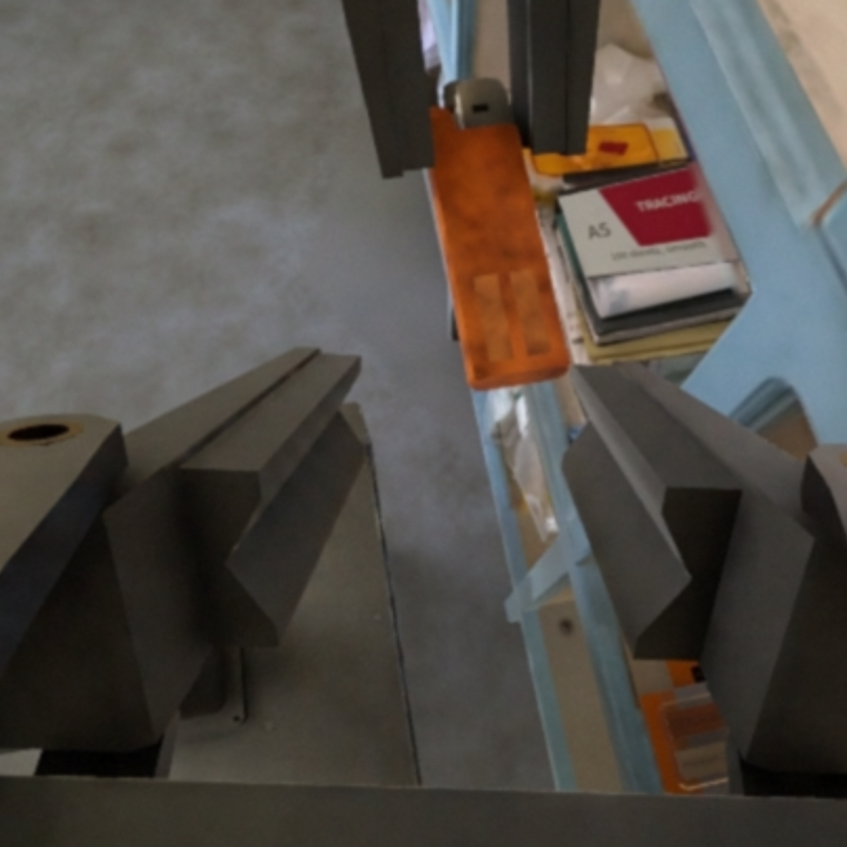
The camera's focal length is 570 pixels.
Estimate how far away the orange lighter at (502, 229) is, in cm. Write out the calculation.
Physical span ≈ 2.3 cm
Edges: (441, 242), (539, 222)
Apparent span = √((539 − 441)² + (242 − 222)²) = 100 px
Depth = focal length × physical span ÷ apparent span = 570 × 2.3 ÷ 100 = 13.1 cm
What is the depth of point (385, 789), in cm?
2.3
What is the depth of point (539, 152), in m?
0.130
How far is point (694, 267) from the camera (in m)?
0.570
